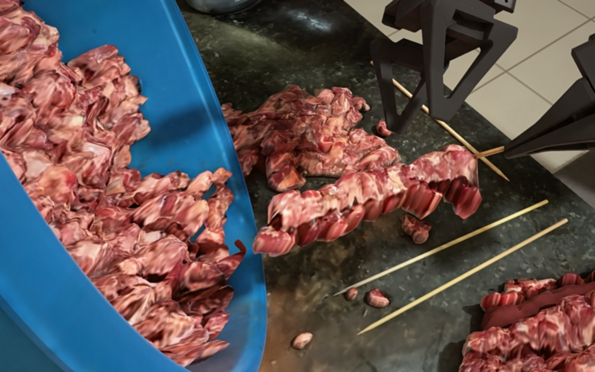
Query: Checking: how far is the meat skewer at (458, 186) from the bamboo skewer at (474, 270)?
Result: My estimate is 0.16 metres.
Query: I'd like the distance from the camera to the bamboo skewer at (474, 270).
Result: The depth is 0.58 metres.
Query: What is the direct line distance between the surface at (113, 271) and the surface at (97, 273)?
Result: I'd say 0.02 metres.
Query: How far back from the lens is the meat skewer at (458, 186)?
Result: The meat skewer at (458, 186) sits about 0.45 metres away.
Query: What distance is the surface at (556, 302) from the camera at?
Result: About 0.52 metres from the camera.
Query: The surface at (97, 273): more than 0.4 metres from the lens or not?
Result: yes
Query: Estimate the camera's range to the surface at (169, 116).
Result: It's roughly 0.66 metres from the lens.
